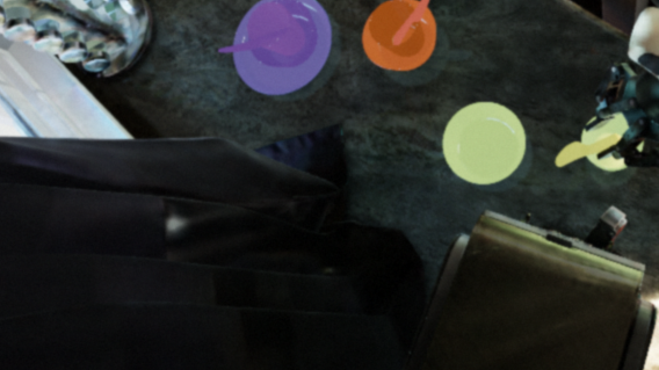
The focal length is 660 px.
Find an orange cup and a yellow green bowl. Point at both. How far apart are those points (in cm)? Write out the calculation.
Orange cup: at (385, 29), depth ≈ 105.2 cm
Yellow green bowl: at (487, 157), depth ≈ 98.3 cm
Difference in the image plane ≈ 25.0 cm
Depth difference = 105.2 - 98.3 = 6.9 cm
Total distance = √(difference in the image plane² + depth difference²) = √(25.0² + 6.9²) = 25.9 cm
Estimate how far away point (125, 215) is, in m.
0.640
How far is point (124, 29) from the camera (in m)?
1.213
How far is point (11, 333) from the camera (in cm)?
40.2
